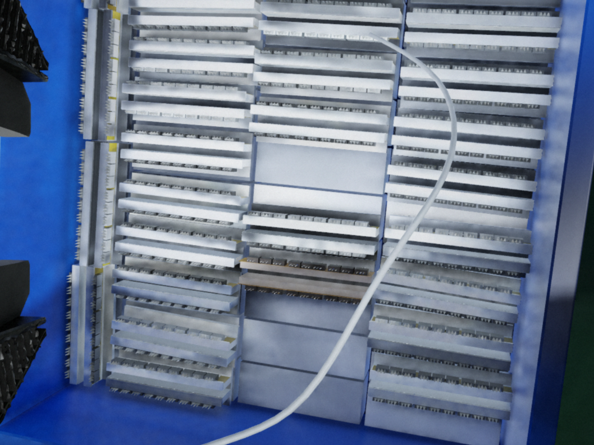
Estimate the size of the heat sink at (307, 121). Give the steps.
Physical size: about 11.2 cm
Edge pixels: (257, 117), (389, 129)
Size in the image = sqrt((389 - 257)^2 + (129 - 117)^2) = 133 px
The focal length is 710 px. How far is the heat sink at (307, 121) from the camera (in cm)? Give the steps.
Distance from the camera = focal length * physical size / size in the image = 710 * 11.2 / 133 = 59.8 cm
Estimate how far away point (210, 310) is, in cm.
61.3
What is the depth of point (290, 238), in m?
0.587
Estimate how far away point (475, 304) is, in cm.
55.9
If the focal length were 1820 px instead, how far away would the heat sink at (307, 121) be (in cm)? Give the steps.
Distance from the camera = focal length * physical size / size in the image = 1820 * 11.2 / 133 = 153.3 cm
